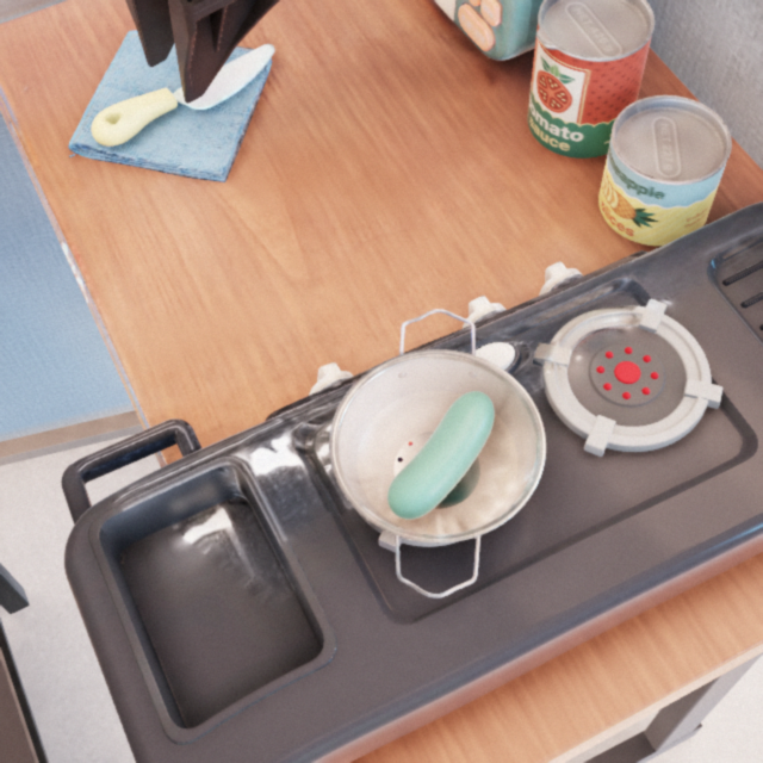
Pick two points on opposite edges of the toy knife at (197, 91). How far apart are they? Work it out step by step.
Actual size ≈ 12.4 cm
Edges: (91, 134), (268, 63)
Size in the image = √((268 - 91)² + (134 - 63)²) = 191 px
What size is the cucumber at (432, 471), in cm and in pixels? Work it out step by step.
Actual size ≈ 7.0 cm
Edges: (398, 516), (489, 399)
Size in the image = √((489 - 398)² + (516 - 399)²) = 148 px
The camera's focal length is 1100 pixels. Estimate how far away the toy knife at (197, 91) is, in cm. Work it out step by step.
Depth = focal length · actual size / size in the image = 1100 · 12.4 / 191 = 71.4 cm
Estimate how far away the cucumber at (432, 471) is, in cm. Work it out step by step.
Depth = focal length · actual size / size in the image = 1100 · 7.0 / 148 = 52.0 cm
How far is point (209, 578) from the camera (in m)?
0.532
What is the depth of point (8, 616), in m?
1.289
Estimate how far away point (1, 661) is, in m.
0.537
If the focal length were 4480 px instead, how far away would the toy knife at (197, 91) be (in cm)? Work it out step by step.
Depth = focal length · actual size / size in the image = 4480 · 12.4 / 191 = 290.8 cm
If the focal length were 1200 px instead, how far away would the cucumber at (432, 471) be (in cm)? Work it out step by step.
Depth = focal length · actual size / size in the image = 1200 · 7.0 / 148 = 56.8 cm
